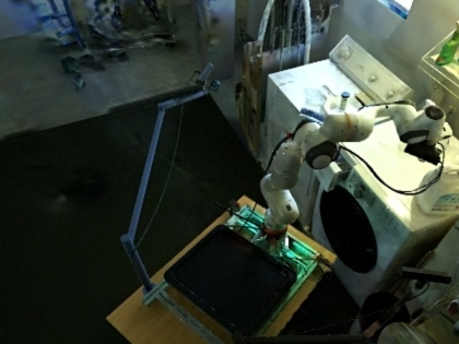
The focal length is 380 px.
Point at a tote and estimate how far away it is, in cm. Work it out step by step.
Location: (206, 272)
Edges: (203, 313), (257, 245)
Apparent size = sqrt((257 - 203)^2 + (313 - 245)^2) = 87 px
Physical size ≈ 37.6 cm
Depth = focal length * physical size / apparent size = 380 * 37.6 / 87 = 164.2 cm
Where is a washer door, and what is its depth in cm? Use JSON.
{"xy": [345, 241], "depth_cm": 222.4}
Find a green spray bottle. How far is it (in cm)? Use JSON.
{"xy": [447, 49], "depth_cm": 204.9}
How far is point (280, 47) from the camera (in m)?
2.944
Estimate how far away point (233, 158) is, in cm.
336.8
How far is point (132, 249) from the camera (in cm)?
140.6
